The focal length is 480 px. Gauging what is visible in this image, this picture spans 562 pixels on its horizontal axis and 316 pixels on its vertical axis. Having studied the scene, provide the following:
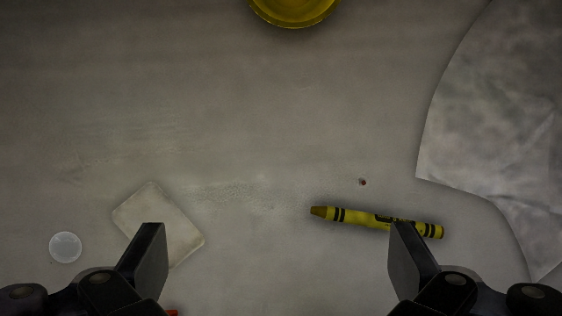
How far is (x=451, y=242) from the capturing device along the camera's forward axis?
0.32m

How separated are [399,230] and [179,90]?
0.18m

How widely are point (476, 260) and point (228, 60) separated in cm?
21.2

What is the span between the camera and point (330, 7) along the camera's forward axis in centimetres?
26.1

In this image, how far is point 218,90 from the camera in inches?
11.88

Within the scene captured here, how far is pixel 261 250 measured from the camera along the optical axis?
0.32 meters

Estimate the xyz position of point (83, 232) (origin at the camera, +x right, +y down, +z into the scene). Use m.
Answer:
(-0.130, 0.049, 0.314)

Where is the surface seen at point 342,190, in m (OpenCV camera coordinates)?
(0.040, 0.021, 0.313)

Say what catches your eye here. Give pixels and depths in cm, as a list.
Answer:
- yellow crayon (429,229): 30.9 cm

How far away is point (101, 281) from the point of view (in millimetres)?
128

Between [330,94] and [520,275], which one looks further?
[520,275]

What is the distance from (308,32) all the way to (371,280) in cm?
16.9

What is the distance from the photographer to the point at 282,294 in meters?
0.32

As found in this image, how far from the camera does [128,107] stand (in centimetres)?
30.2

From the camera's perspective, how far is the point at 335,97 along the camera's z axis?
0.30m

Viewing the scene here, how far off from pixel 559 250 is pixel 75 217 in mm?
322

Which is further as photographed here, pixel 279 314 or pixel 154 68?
pixel 279 314
